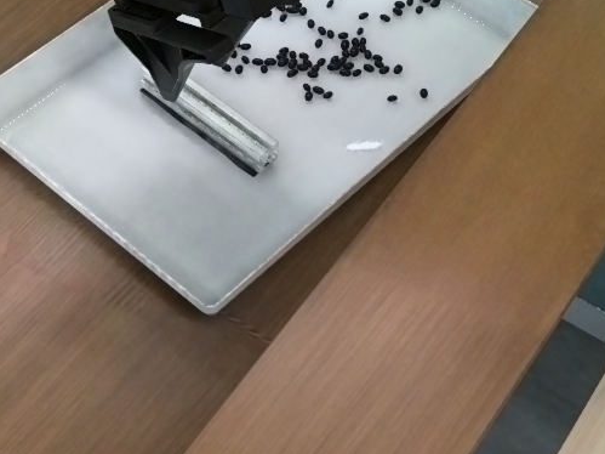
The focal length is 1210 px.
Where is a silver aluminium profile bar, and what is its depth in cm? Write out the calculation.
Location: (217, 134)
Endpoints: (195, 132), (219, 99)
Apparent size = sqrt((219 - 195)^2 + (132 - 99)^2) = 41 px
Physical size ≈ 3.2 cm
Distance from the camera = focal length * physical size / apparent size = 1210 * 3.2 / 41 = 94.4 cm
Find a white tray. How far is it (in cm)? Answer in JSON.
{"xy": [132, 182], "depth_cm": 87.2}
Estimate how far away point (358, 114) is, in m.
0.91
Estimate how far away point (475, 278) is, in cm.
68.9
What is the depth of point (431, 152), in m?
0.75
